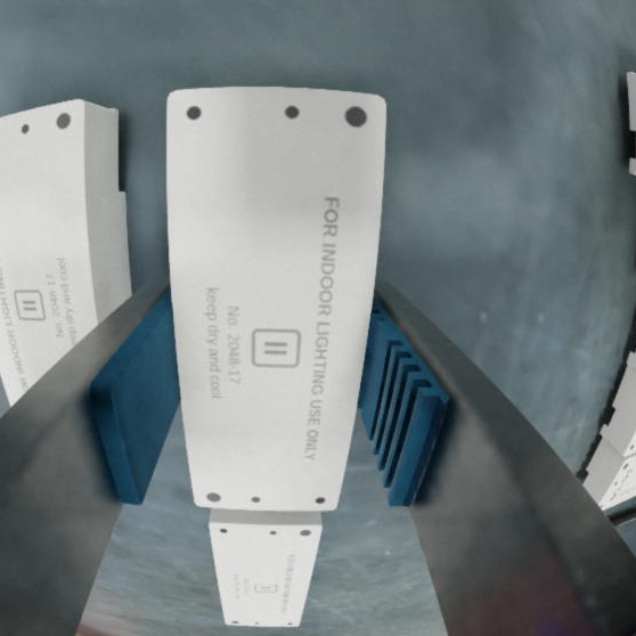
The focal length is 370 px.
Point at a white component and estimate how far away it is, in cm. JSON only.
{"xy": [266, 295], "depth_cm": 6.7}
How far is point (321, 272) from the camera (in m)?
0.07
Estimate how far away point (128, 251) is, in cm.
9.9
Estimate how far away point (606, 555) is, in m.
0.02
